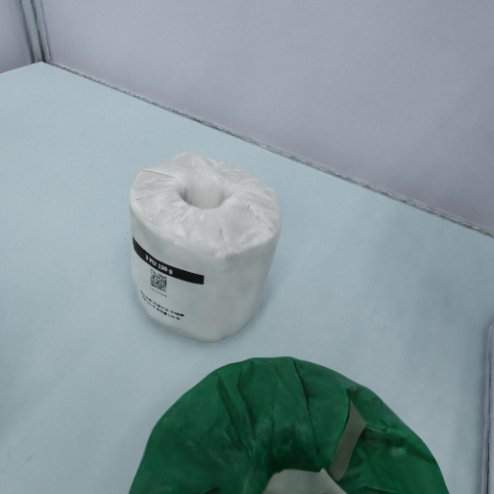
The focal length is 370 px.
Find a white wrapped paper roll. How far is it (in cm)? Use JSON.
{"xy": [236, 216], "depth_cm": 24.0}
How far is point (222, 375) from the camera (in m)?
0.162
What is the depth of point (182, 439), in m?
0.140
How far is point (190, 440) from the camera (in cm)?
14.0
